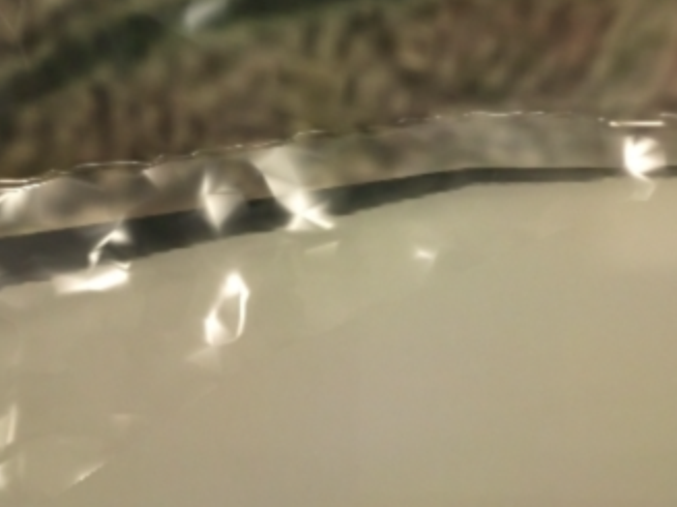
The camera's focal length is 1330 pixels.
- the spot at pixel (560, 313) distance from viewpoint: 12 cm
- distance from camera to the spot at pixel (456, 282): 12 cm
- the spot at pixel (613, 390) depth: 12 cm
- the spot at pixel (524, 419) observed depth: 12 cm
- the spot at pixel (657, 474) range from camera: 12 cm
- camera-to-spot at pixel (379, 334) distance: 12 cm
